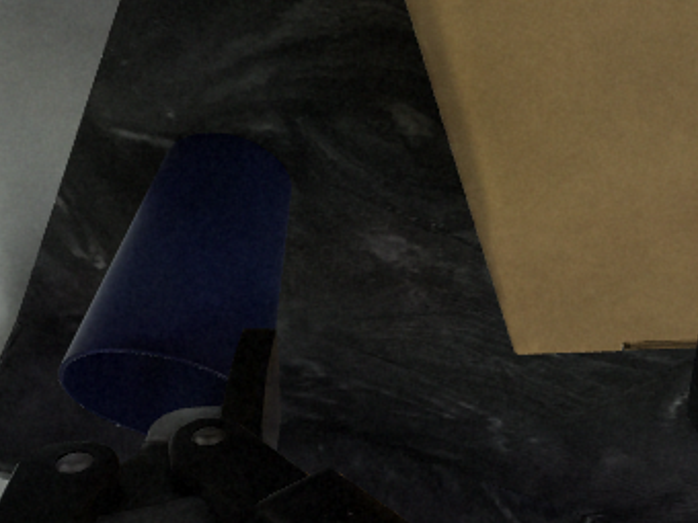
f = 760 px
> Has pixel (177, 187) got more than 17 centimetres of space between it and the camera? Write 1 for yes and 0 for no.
1
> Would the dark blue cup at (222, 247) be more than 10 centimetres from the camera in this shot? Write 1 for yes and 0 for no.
1
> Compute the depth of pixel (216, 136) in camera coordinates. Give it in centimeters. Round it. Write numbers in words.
thirty-three centimetres
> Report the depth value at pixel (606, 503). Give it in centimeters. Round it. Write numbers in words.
sixty-four centimetres
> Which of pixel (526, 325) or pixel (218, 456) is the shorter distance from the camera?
pixel (218, 456)
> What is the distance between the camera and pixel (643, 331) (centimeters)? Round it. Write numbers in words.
twenty-eight centimetres
